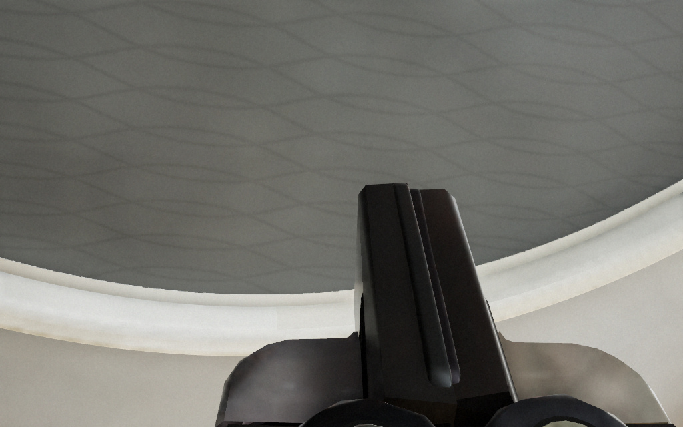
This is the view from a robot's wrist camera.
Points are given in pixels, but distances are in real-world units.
The segment joining the spot at pixel x=446, y=233 and the spot at pixel x=43, y=349 has a length of 183 mm.
When the spot at pixel x=663, y=283 and the spot at pixel x=61, y=199 are compared by distance to the camera, the closer is the spot at pixel x=61, y=199.
Seen from the camera, the spot at pixel x=351, y=279 lies at a depth of 186 mm.
When the spot at pixel x=43, y=349 and the spot at pixel x=133, y=158 are compared by camera distance, the farther is the spot at pixel x=43, y=349.
From the lens, the spot at pixel x=446, y=233 is about 68 mm away.
The z-distance from the camera to the spot at pixel x=509, y=293 is 182 mm.
